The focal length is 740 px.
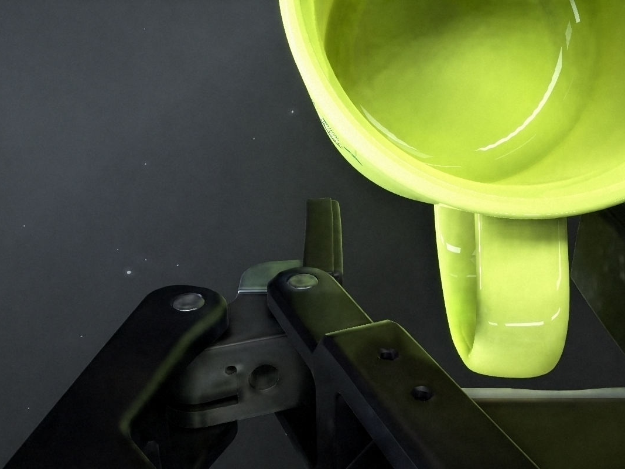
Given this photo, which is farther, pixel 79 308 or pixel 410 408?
pixel 79 308

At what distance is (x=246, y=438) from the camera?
225mm

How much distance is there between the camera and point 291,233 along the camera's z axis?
0.726ft

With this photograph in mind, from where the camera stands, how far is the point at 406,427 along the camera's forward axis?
82 millimetres

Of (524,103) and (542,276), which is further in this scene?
(524,103)

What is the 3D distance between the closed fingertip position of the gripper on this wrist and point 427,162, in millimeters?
43

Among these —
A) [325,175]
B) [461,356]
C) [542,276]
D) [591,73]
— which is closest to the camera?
[542,276]

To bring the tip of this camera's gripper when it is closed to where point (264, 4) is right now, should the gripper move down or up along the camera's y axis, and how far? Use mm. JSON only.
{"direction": "up", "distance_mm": 67}

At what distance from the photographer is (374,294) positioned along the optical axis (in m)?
0.221

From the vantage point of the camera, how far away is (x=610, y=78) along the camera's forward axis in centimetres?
18.6

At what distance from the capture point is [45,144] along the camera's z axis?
0.731 feet

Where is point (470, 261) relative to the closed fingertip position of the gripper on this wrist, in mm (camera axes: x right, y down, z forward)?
(10, 8, 27)

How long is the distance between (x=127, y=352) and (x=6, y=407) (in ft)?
0.484

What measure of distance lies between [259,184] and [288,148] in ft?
0.046

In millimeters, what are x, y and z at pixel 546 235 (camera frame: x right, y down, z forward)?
(43, 0, 138)

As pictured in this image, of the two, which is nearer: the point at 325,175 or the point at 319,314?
the point at 319,314

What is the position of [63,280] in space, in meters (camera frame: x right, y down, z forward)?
(-0.077, 0.014, 0.225)

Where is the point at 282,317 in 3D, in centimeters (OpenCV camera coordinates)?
(-0.5, 1.3, 11.5)

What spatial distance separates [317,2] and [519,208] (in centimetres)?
6.5

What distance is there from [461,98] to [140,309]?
0.128 meters

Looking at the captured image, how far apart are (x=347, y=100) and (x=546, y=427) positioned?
6.4 cm

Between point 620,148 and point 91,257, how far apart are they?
0.500 ft

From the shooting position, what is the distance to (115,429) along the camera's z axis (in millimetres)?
88

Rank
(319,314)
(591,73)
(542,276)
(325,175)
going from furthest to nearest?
(325,175), (591,73), (542,276), (319,314)

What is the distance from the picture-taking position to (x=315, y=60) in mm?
123

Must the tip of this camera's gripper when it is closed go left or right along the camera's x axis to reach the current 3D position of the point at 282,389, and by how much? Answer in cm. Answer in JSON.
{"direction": "left", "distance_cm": 3.8}

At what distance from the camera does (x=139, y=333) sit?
0.108 m
